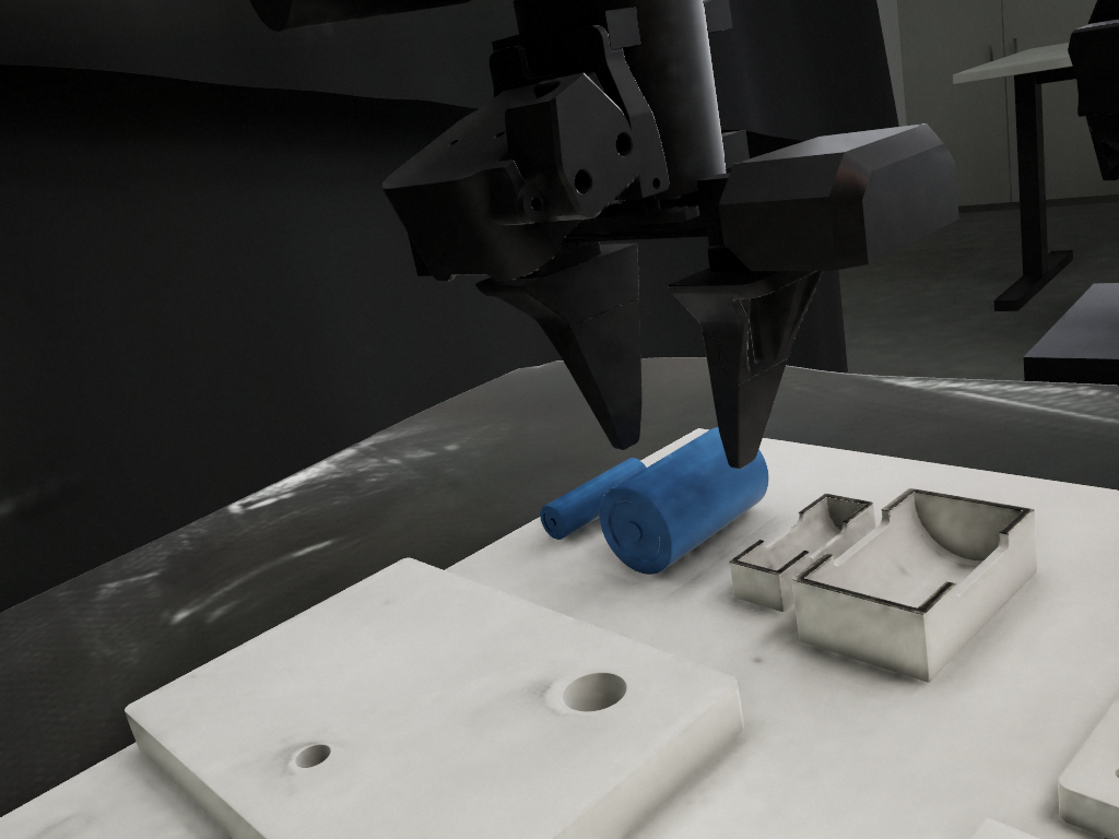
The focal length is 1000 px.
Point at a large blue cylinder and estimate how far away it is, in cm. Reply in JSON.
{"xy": [702, 503], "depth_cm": 33.9}
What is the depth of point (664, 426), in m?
0.498
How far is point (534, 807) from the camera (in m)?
0.222
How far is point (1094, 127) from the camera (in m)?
0.479
